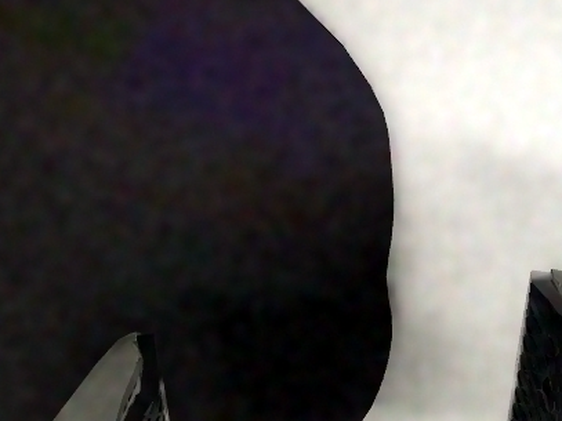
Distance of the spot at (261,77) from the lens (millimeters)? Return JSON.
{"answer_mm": 118}
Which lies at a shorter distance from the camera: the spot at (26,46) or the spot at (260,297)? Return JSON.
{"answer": "spot at (26,46)"}
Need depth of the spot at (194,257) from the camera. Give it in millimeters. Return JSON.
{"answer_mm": 133}
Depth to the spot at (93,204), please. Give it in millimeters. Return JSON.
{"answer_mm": 128}
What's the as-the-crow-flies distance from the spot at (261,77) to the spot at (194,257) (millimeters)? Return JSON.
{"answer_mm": 32}
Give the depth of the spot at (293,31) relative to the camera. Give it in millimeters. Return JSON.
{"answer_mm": 115}
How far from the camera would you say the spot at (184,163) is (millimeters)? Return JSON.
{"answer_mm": 124}
